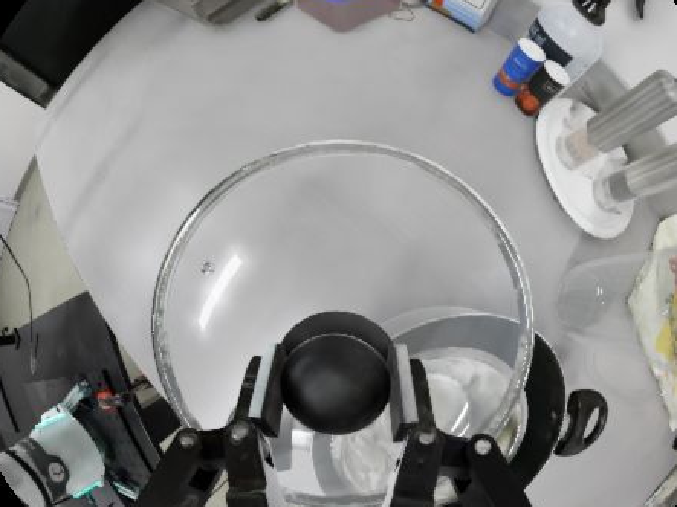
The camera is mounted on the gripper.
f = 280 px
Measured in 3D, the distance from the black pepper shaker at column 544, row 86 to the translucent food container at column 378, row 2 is 260 mm.
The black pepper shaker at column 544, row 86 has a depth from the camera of 245 mm.
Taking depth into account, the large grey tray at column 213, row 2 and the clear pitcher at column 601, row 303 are 648 mm apart.
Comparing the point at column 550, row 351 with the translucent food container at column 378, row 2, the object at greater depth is the translucent food container at column 378, row 2.
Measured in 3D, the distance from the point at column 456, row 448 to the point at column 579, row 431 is 260 mm.
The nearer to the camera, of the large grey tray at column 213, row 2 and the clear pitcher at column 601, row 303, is the clear pitcher.
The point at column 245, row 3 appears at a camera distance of 335 mm.
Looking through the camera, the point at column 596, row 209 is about 295 mm away.
